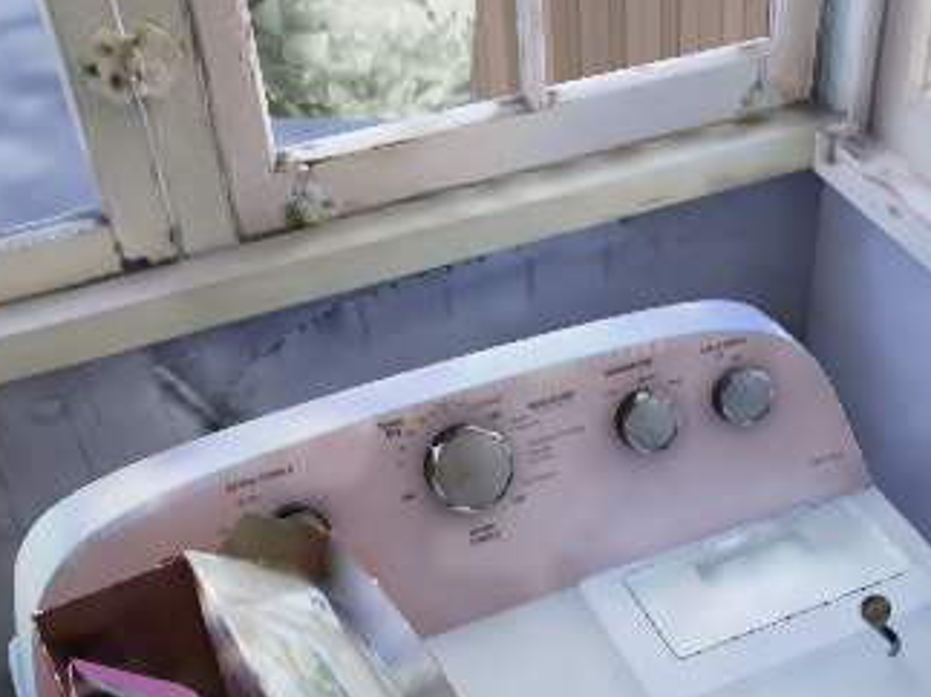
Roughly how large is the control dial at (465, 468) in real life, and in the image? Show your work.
Real size ≈ 7.0 cm
Endpoints: (423, 468), (513, 468)
Size in the image = 513 - 423 = 90 px
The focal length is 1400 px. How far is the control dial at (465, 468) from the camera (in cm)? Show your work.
Distance = focal length * real size / size in the image = 1400 * 7.0 / 90 = 108.9 cm
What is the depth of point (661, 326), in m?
1.157
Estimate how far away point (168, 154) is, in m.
1.127
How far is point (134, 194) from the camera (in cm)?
113.3
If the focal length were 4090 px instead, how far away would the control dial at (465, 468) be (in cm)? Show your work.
Distance = focal length * real size / size in the image = 4090 * 7.0 / 90 = 318.1 cm
